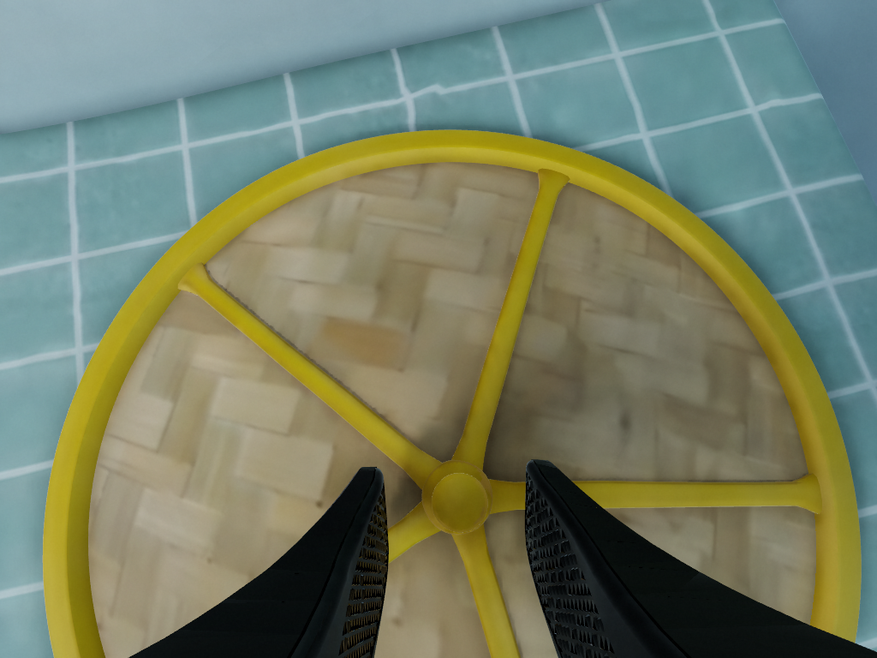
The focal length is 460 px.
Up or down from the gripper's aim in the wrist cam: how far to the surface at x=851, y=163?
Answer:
8.4 centimeters up
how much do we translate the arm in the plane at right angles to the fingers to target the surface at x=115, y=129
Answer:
13.7 centimeters to the left and 9.8 centimeters up
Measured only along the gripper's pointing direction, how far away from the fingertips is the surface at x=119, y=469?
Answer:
roughly 3.1 centimeters
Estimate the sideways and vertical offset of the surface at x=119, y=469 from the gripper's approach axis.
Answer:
10.3 centimeters to the left and 1.1 centimeters down
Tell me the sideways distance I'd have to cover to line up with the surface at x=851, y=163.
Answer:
16.7 centimeters to the right
